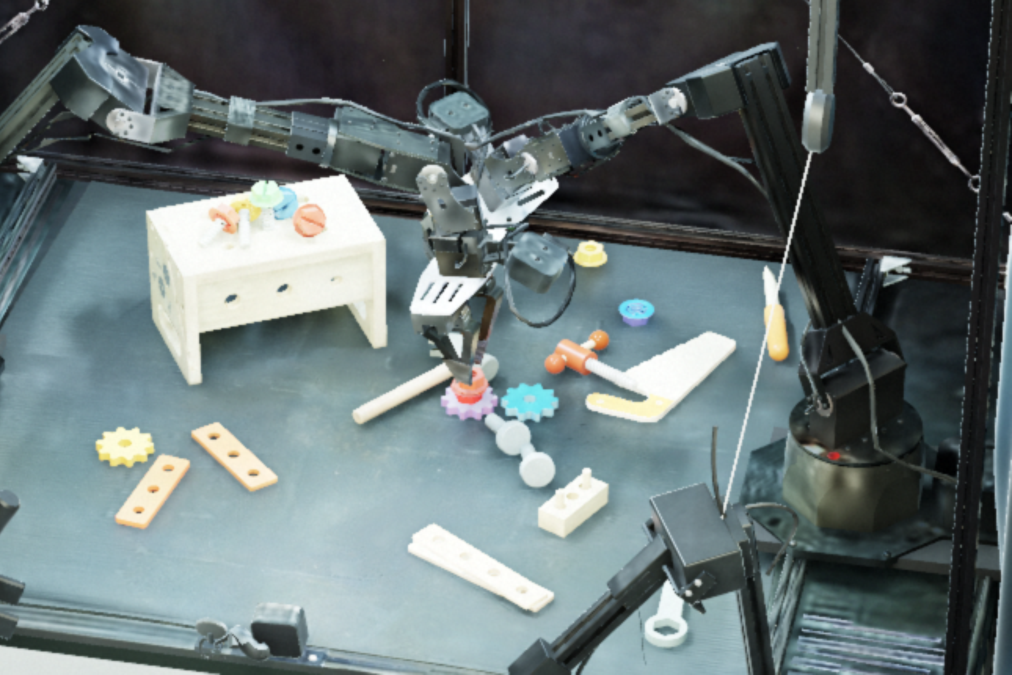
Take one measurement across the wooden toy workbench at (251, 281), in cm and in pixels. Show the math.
True size ~ 24.1 cm
Opposite edges: (152, 300), (385, 257)
Size in the image = sqrt((385 - 152)**2 + (300 - 257)**2) = 237 px
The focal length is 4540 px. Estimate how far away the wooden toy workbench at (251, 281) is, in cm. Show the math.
Depth = focal length * true size / size in the image = 4540 * 24.1 / 237 = 461.7 cm
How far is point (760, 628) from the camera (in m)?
3.660
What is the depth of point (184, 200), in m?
4.706
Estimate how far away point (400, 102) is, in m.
4.631
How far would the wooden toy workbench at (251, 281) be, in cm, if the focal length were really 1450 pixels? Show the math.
Depth = focal length * true size / size in the image = 1450 * 24.1 / 237 = 147.4 cm
